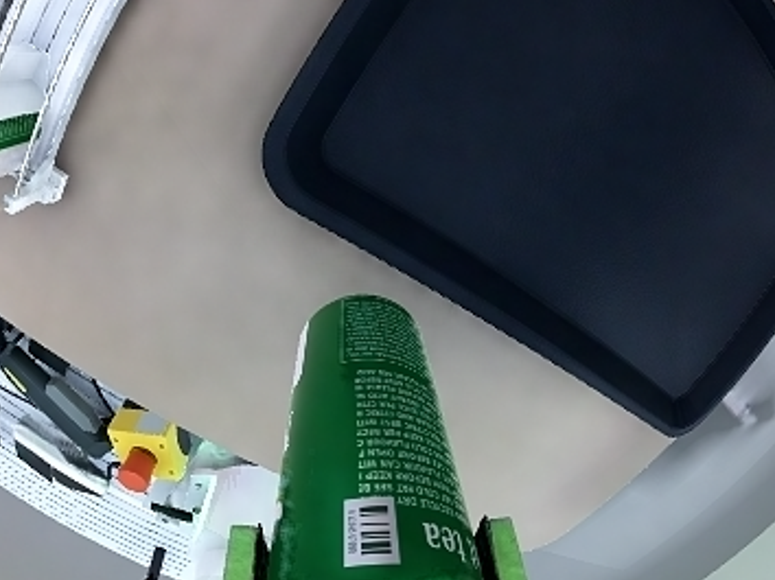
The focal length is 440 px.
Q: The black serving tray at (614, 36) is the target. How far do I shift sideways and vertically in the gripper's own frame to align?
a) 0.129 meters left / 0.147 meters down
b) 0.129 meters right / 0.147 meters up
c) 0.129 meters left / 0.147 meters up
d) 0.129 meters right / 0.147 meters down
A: b
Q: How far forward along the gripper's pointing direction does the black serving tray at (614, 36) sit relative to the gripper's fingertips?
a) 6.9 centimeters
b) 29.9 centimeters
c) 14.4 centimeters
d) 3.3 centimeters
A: c
